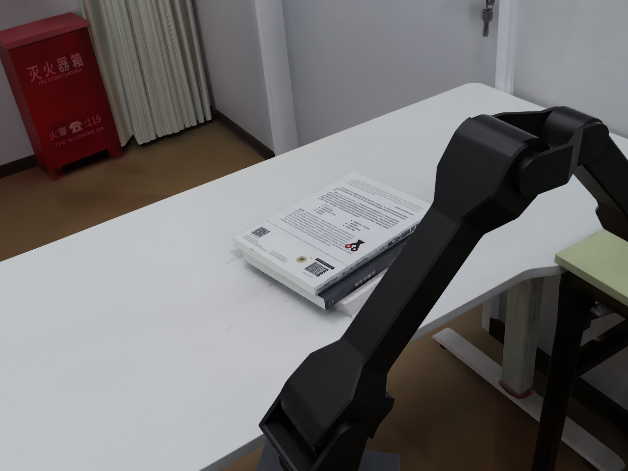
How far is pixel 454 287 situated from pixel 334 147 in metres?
0.492

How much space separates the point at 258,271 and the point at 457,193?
0.553 metres

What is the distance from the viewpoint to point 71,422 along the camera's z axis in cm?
87.3

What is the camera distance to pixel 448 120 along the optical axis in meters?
1.466

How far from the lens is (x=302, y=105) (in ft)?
8.773

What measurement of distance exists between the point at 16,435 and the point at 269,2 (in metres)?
1.959

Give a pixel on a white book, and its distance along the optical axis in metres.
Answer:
(378, 212), 1.095 metres

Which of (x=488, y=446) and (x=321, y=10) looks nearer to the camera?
(x=488, y=446)

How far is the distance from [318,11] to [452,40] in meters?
0.665

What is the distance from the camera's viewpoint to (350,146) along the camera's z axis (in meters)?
1.411

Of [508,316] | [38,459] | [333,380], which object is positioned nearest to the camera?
[333,380]

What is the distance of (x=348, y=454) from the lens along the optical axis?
60.4 cm

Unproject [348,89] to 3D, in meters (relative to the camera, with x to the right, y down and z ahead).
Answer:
(0.113, -0.476, 2.341)

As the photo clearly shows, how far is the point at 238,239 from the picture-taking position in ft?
3.539

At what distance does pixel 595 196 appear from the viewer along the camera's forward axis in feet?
2.354

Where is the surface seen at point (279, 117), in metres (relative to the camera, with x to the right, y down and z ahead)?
(-0.130, -0.451, 2.736)

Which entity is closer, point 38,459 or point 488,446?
point 38,459

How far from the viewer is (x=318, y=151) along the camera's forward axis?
1406 mm
